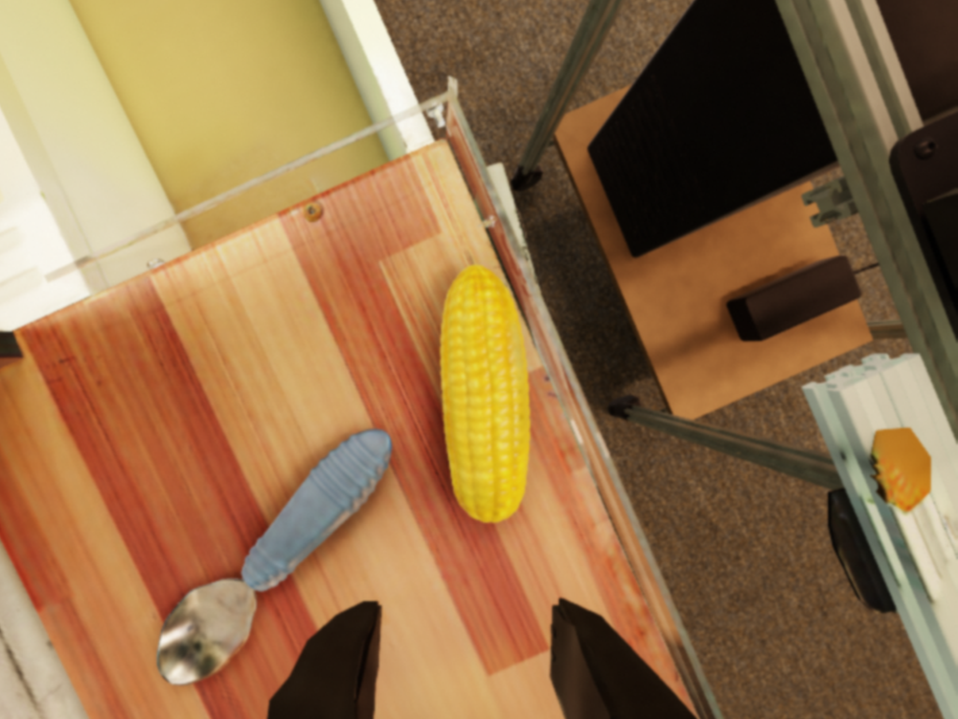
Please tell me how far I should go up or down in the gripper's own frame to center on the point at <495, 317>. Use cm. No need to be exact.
You'd move 9 cm up.
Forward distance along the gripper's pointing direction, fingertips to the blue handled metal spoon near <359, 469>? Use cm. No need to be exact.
Around 5 cm forward.
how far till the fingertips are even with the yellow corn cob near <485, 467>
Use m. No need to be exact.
About 0.04 m along the axis.
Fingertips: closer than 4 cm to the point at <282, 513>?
nope
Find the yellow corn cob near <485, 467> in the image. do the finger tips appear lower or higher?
The finger tips are lower in the image.
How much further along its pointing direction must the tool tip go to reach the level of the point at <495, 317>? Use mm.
That'd be 35 mm.
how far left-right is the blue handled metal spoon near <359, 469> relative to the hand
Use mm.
It comes to 37 mm left.
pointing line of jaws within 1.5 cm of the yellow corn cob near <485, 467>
nope
